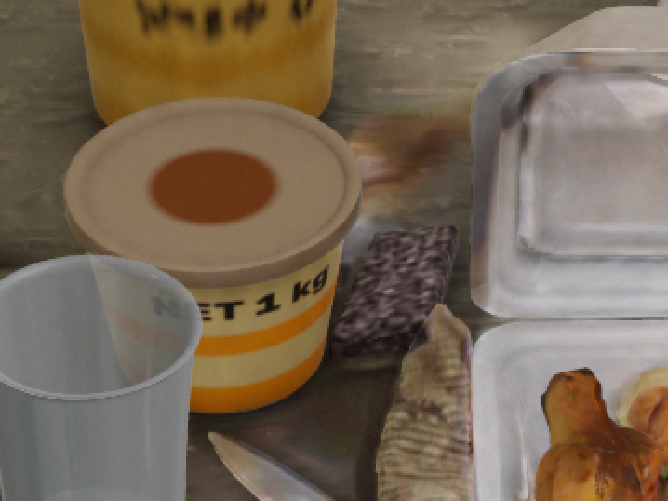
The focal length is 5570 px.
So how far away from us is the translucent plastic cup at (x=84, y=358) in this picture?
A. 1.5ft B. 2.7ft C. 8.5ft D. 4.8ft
C. 8.5ft
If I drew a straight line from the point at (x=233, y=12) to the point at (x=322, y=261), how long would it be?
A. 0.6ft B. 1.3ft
A. 0.6ft
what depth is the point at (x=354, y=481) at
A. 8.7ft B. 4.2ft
A. 8.7ft
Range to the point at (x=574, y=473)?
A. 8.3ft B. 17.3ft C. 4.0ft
A. 8.3ft
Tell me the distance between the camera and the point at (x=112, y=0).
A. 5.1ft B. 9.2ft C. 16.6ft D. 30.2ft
B. 9.2ft
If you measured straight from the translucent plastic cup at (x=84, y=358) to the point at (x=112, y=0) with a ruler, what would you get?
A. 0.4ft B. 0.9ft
B. 0.9ft
